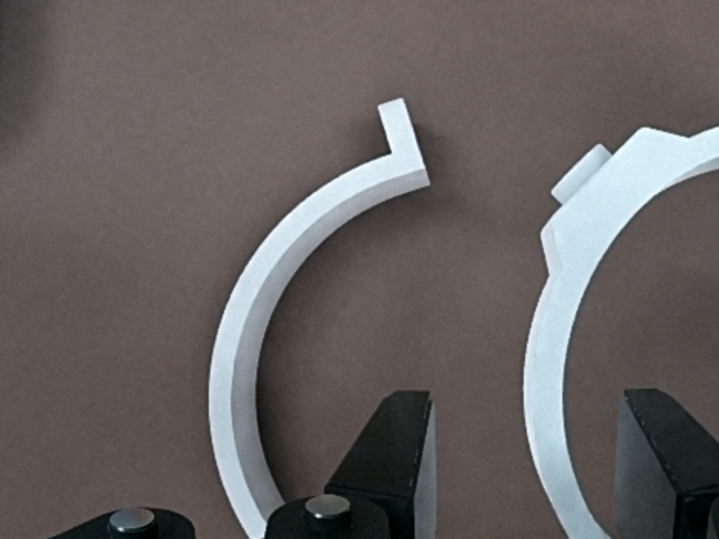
Input: The white curved bracket located at (604, 185) is how far from the point at (229, 137)?
Output: Approx. 162 mm.
Input: Estimate the distance from the camera to the point at (598, 220).
Output: Approx. 153 mm.
Input: From the camera, how far is the point at (126, 42)?
Output: Approx. 290 mm.
